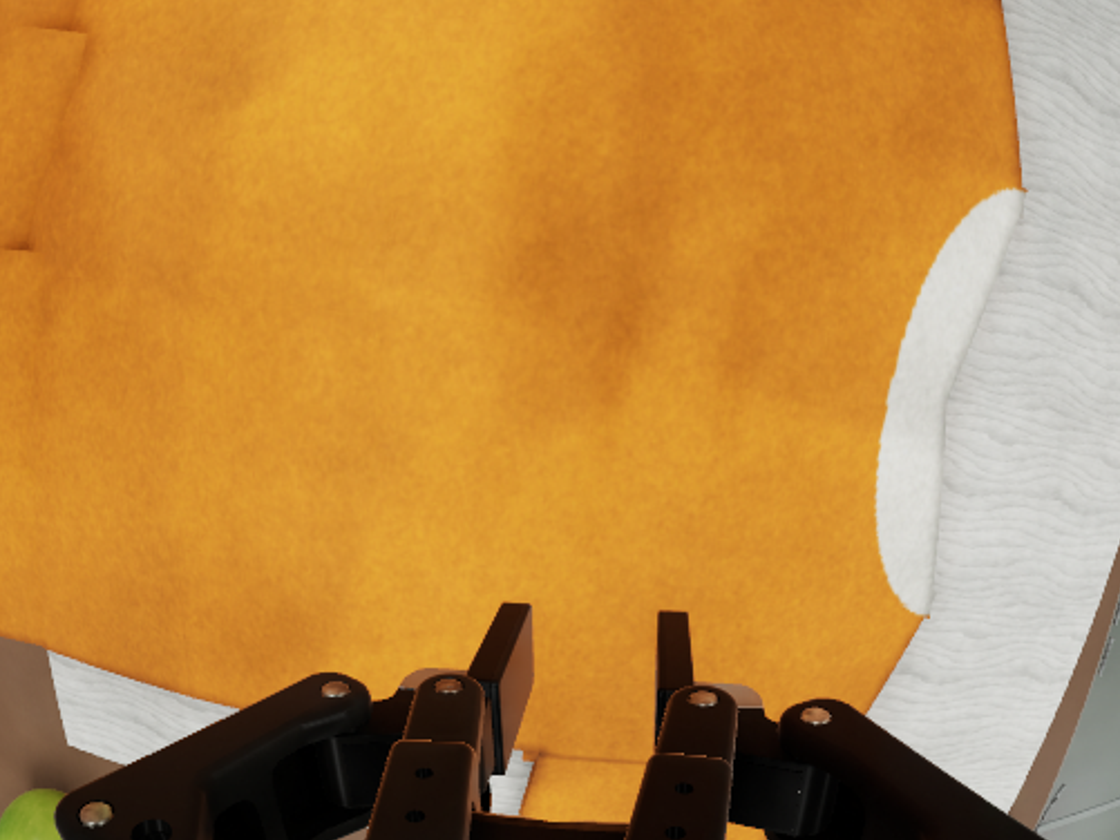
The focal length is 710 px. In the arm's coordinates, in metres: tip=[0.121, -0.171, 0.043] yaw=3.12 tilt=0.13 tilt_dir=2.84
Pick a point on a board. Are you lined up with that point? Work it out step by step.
Board: pixel (1054, 342)
Going straight down, the gripper lands at: (580, 543)
Offset right in the picture: about 0.175 m
Offset up in the picture: about 0.071 m
Picture right, in the arm's axes = (cos(yaw), sin(yaw)) = (cos(3.12), sin(3.12)) = (-1.000, 0.022)
Picture up, in the arm's axes = (-sin(yaw), cos(yaw)) = (-0.022, -1.000)
Move = offset right * picture right + offset up * picture up = 0.175 * (-1.000, 0.022) + 0.071 * (-0.022, -1.000) = (-0.177, -0.067) m
Goal = tip + move = (0.121, -0.171) + (-0.177, -0.067) = (-0.056, -0.238) m
Length of the move = sqrt((-0.177)^2 + (-0.067)^2) = 0.189 m
Lined up (within 0.02 m)? 0.189 >= 0.02, so no
